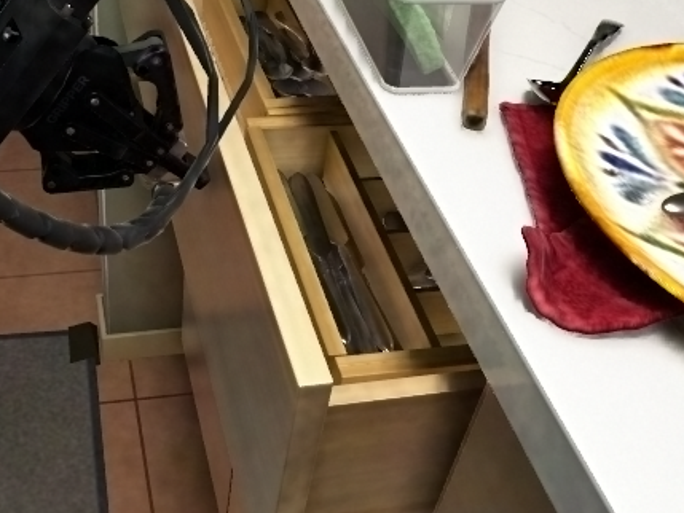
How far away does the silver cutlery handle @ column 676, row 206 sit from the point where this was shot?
45 cm

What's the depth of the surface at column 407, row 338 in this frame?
64 cm

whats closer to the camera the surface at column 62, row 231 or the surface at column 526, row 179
the surface at column 62, row 231

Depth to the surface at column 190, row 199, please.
70 cm

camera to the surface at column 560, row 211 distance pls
48 cm

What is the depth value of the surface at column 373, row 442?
51 cm

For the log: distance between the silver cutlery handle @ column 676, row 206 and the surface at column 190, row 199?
37 cm

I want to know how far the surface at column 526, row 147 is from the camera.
52 cm

